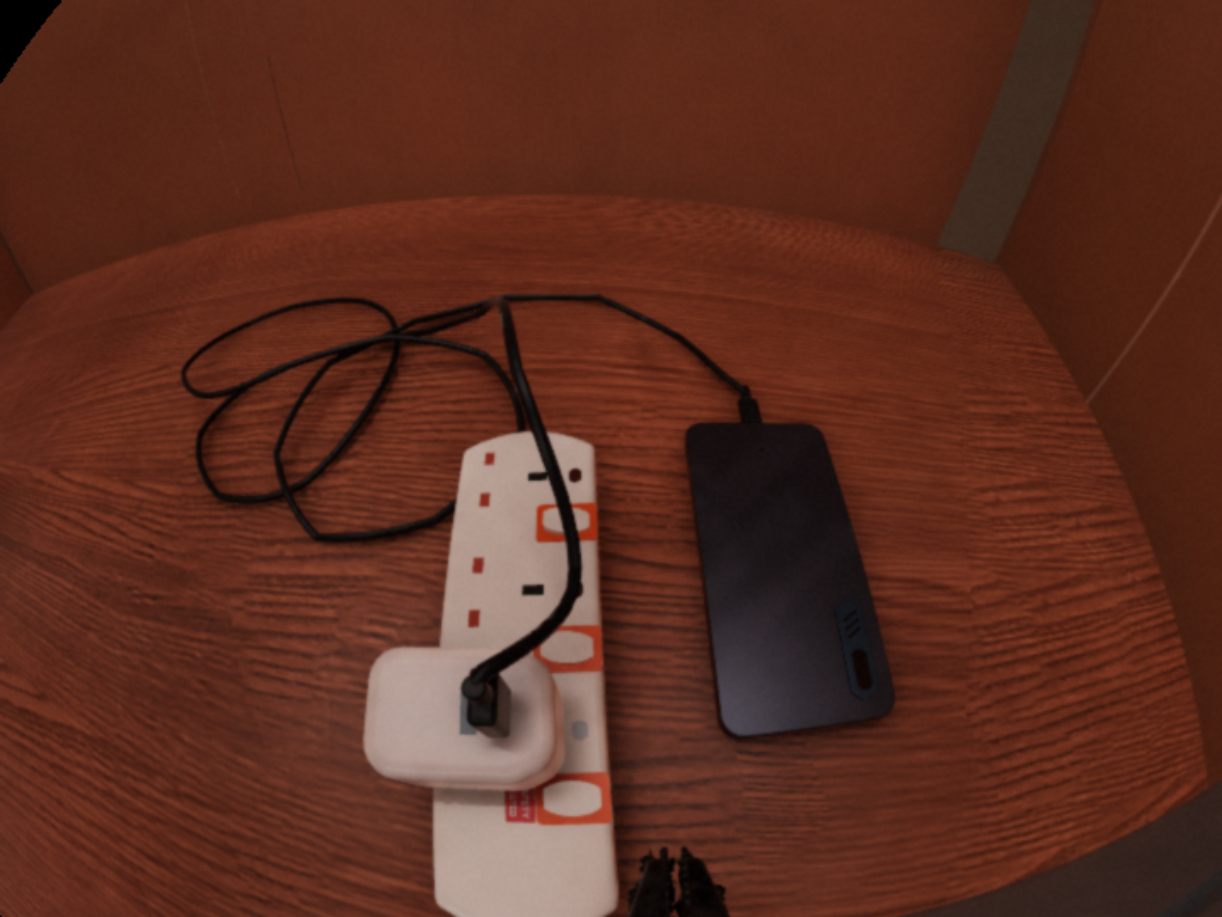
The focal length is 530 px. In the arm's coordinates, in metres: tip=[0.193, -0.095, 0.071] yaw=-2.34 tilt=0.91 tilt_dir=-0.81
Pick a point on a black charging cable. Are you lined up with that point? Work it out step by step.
Black charging cable: at (503, 657)
Spot straight below the gripper: (652, 850)
Error right in the image ~ -0.041 m
Error up in the image ~ 0.049 m
Image right, in the arm's axes = (cos(yaw), sin(yaw)) = (cos(-2.34), sin(-2.34)) = (-0.696, -0.718)
Image up, in the arm's axes = (-sin(yaw), cos(yaw)) = (0.718, -0.696)
Move = error right * image right + error up * image up = -0.041 * (-0.696, -0.718) + 0.049 * (0.718, -0.696) = (0.064, -0.005) m
Target = tip + move = (0.193, -0.095) + (0.064, -0.005) = (0.257, -0.100) m
Length of the move = sqrt(0.064**2 + (-0.005)**2) = 0.064 m
Lined up (within 0.02 m)? 0.064 >= 0.02, so no
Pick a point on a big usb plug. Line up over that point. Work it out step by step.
Big usb plug: at (493, 696)
Spot straight below the gripper: (652, 850)
Error right in the image ~ -0.043 m
Error up in the image ~ 0.040 m
Image right, in the arm's axes = (cos(yaw), sin(yaw)) = (cos(-2.34), sin(-2.34)) = (-0.696, -0.718)
Image up, in the arm's axes = (-sin(yaw), cos(yaw)) = (0.718, -0.696)
Move = error right * image right + error up * image up = -0.043 * (-0.696, -0.718) + 0.040 * (0.718, -0.696) = (0.059, 0.003) m
Target = tip + move = (0.193, -0.095) + (0.059, 0.003) = (0.252, -0.092) m
Length of the move = sqrt(0.059**2 + 0.003**2) = 0.059 m
Already lined up (within 0.02 m)? 0.059 >= 0.02, so no
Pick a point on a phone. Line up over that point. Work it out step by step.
Phone: at (786, 558)
Spot straight below the gripper: (652, 850)
Error right in the image ~ 0.060 m
Error up in the image ~ 0.122 m
Image right, in the arm's axes = (cos(yaw), sin(yaw)) = (cos(-2.34), sin(-2.34)) = (-0.696, -0.718)
Image up, in the arm's axes = (-sin(yaw), cos(yaw)) = (0.718, -0.696)
Move = error right * image right + error up * image up = 0.060 * (-0.696, -0.718) + 0.122 * (0.718, -0.696) = (0.046, -0.128) m
Target = tip + move = (0.193, -0.095) + (0.046, -0.128) = (0.239, -0.223) m
Length of the move = sqrt(0.046**2 + (-0.128)**2) = 0.136 m
Already lined up (within 0.02 m)? 0.136 >= 0.02, so no
